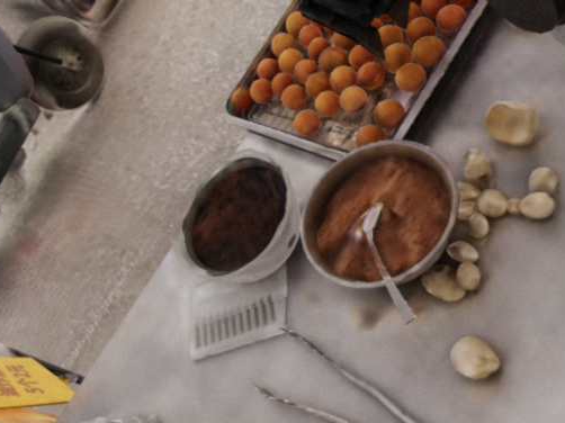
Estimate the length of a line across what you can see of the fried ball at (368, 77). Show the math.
True size ≈ 3.5 cm
Opposite edges: (361, 85), (380, 66)
Size in the image = √((380 - 361)² + (85 - 66)²) = 27 px
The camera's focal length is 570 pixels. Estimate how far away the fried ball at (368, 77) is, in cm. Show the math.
Depth = focal length × true size / size in the image = 570 × 3.5 / 27 = 73.9 cm
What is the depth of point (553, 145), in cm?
63.1
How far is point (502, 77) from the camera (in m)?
0.704
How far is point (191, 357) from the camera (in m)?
0.786
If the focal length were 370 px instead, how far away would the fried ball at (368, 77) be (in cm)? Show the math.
Depth = focal length × true size / size in the image = 370 × 3.5 / 27 = 48.0 cm
